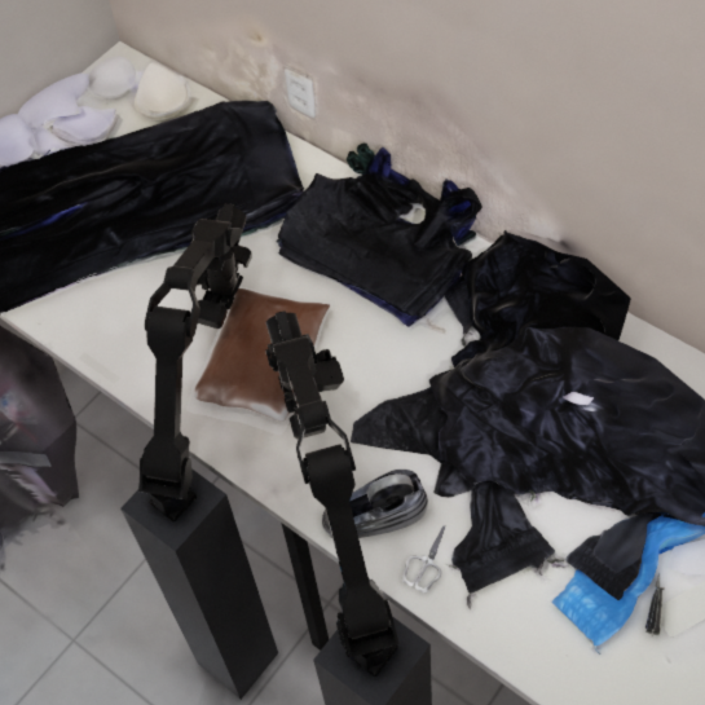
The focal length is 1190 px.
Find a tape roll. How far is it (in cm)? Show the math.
Position in the image: (384, 494)
Opposite edges: (368, 497), (412, 483)
Apparent span = sqrt((412 - 368)^2 + (497 - 483)^2) = 46 px
Physical span: about 8.0 cm
Depth = focal length * physical span / apparent span = 1190 * 8.0 / 46 = 207.0 cm
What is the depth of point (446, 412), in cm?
220.1
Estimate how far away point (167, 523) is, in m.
2.18
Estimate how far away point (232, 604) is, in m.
2.49
